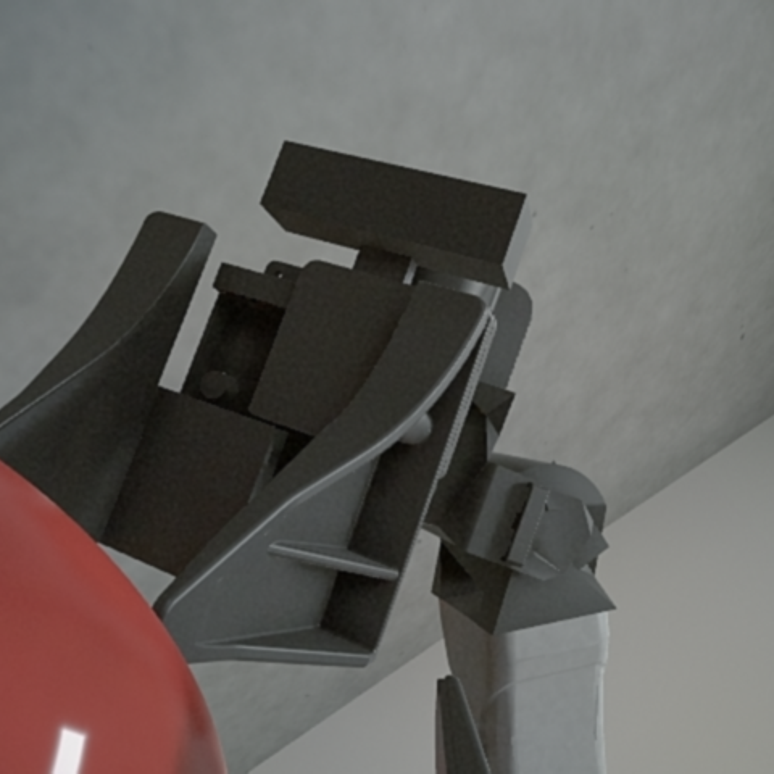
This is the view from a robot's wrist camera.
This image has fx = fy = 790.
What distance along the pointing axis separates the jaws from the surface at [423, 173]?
0.188 meters.
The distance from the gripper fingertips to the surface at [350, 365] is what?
0.123 meters.
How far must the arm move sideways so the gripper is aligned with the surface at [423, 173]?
Right by 0.029 meters.
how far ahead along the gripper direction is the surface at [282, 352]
0.130 meters.
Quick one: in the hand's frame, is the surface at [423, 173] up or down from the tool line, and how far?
Up by 0.030 meters.
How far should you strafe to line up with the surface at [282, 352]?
Left by 0.015 meters.
